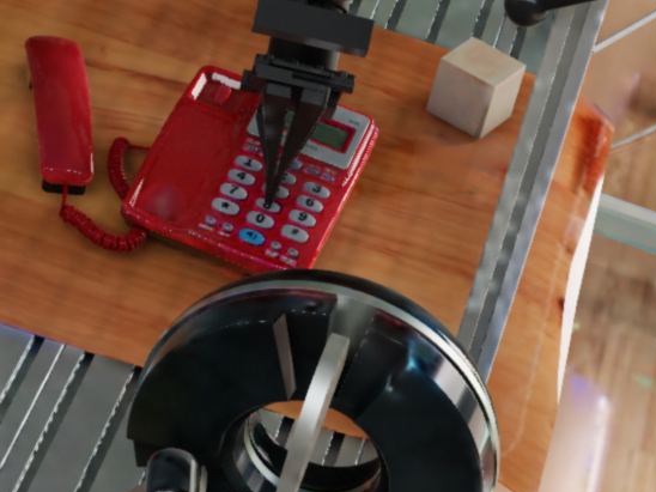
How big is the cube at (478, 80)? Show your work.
Physical size ≈ 8.1 cm
Opposite edges: (454, 125), (496, 49)
Size in pixels = √((496 − 454)² + (125 − 49)²) = 87 px
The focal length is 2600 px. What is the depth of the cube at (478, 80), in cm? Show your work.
Distance = focal length × physical size ÷ size in pixels = 2600 × 8.1 ÷ 87 = 242.1 cm
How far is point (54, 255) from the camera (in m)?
2.064
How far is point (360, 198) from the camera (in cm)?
223.5
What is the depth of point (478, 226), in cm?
224.5
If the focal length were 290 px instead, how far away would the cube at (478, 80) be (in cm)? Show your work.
Distance = focal length × physical size ÷ size in pixels = 290 × 8.1 ÷ 87 = 27.0 cm
